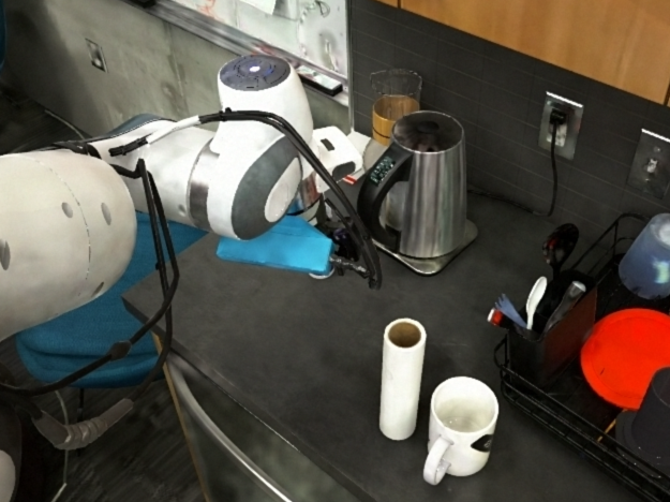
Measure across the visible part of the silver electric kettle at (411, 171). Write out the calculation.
True size ≈ 25.0 cm
Opposite edges: (411, 112), (411, 258)
Size in the image = 258 − 112 = 146 px
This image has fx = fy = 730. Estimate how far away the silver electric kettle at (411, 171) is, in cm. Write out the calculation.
Depth = focal length × true size / size in the image = 730 × 25.0 / 146 = 125.0 cm
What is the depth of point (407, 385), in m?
0.935
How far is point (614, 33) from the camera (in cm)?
74.3
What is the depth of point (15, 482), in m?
0.379
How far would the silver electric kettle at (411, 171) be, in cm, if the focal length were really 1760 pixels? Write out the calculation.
Depth = focal length × true size / size in the image = 1760 × 25.0 / 146 = 301.4 cm
